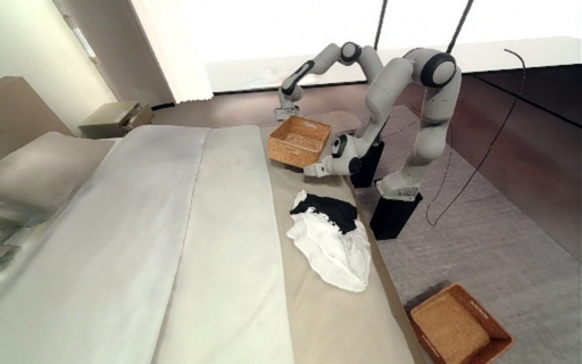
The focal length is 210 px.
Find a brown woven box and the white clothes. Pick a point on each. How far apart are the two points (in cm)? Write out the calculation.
Brown woven box: pixel (297, 147), depth ≈ 105.6 cm
White clothes: pixel (323, 237), depth ≈ 85.9 cm
Offset in the image plane ≈ 41.9 cm
Depth offset = 105.6 − 85.9 = 19.7 cm
Total distance = √(offset in the image plane² + depth offset²) = √(41.9² + 19.7²) = 46.3 cm
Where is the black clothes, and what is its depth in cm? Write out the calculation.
Pixel: (343, 220)
Opposite edges: (300, 200), (354, 222)
Apparent size = √((354 − 300)² + (222 − 200)²) = 58 px
Actual size ≈ 27.9 cm
Depth = focal length × actual size ÷ apparent size = 210 × 27.9 ÷ 58 = 101.0 cm
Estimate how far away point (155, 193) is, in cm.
110.8
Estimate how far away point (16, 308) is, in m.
0.723
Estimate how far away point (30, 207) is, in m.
1.089
